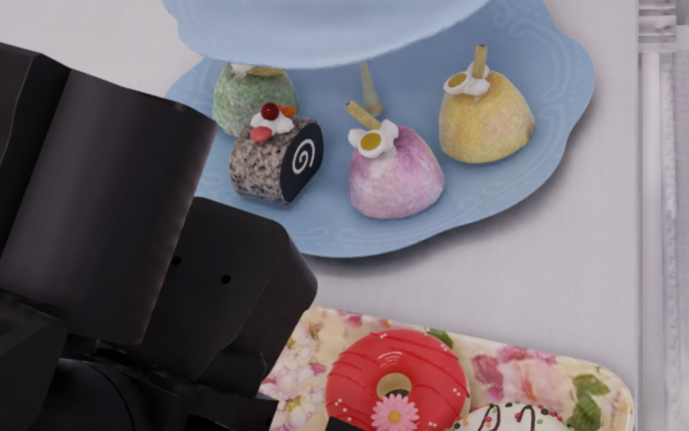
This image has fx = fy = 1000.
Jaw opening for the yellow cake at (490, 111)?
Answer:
~5.2 cm
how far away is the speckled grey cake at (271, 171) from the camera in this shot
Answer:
~55.1 cm
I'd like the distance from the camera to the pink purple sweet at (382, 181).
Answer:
~54.0 cm
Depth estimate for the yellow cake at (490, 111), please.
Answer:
~55.4 cm
